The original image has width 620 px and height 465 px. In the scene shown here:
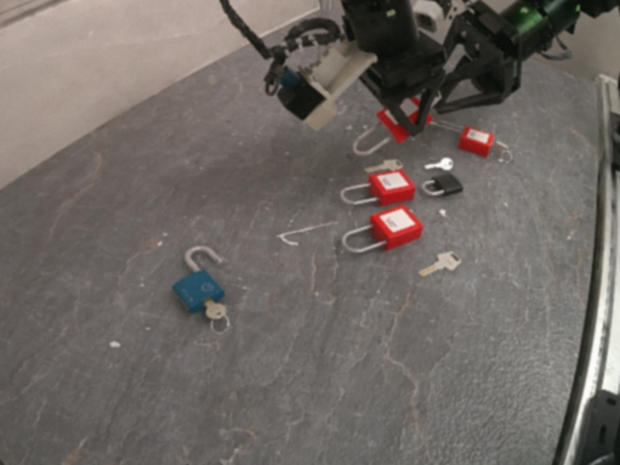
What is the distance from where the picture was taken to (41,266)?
1.421 ft

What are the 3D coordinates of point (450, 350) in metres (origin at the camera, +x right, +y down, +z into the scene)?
(0.128, 0.106, 0.388)

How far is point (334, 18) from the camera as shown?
1.022 meters

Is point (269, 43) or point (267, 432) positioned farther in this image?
point (269, 43)

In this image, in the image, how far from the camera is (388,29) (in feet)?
1.147

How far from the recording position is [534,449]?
316mm

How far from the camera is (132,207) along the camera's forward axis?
50.9cm

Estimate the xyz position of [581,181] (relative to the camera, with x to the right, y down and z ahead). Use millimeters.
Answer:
(396, -65, 576)

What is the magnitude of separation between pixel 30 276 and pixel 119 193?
15.6 centimetres

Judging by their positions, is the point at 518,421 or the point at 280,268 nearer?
the point at 518,421

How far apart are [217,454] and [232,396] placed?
0.171ft

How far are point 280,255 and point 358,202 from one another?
4.41 inches

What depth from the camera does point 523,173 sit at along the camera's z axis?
0.583 metres

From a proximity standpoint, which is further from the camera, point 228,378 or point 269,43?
point 269,43

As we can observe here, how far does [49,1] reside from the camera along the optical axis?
494mm

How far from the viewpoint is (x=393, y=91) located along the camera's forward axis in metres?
0.379

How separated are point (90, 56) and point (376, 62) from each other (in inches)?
18.33
